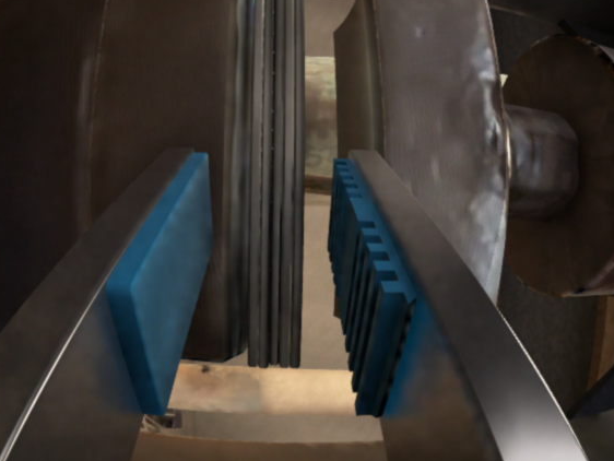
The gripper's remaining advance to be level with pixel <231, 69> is 24mm.
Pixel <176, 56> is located 45mm from the end effector's fingertips.
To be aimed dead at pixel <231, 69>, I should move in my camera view up.
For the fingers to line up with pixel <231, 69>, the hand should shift 10mm left.
